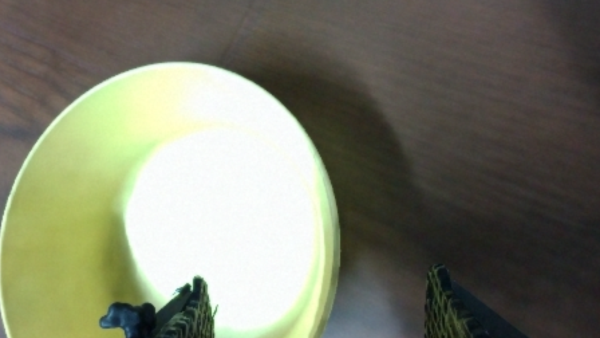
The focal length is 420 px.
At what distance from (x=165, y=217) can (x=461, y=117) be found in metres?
0.127

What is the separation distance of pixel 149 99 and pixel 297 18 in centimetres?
7.5

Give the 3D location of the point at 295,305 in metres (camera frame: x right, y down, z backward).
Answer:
(-0.002, 0.051, -0.160)

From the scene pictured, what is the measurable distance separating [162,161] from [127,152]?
16 millimetres

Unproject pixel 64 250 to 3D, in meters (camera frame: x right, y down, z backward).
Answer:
(-0.093, 0.032, -0.162)

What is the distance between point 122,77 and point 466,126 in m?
0.128

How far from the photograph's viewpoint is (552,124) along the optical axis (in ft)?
0.509

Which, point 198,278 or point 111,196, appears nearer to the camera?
point 198,278

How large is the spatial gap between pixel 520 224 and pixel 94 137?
16.1 cm

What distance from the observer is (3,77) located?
0.216 m

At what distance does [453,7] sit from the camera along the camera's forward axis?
16.9 cm

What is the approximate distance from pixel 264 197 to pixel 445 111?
78 mm

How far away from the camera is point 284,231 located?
6.55 inches

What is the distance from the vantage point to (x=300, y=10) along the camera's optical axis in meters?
0.184

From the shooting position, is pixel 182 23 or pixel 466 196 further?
pixel 182 23

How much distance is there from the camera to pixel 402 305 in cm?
15.7

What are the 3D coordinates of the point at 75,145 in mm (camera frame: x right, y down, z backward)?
(-86, -9, -156)

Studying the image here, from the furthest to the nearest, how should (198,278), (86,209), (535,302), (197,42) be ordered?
(197,42) > (86,209) > (535,302) > (198,278)

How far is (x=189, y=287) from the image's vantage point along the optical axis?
0.091 meters

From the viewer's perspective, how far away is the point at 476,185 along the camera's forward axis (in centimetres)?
15.7

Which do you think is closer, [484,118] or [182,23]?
[484,118]

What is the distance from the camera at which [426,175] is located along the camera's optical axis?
16.2 cm

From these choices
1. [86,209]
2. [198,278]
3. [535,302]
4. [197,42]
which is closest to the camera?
[198,278]
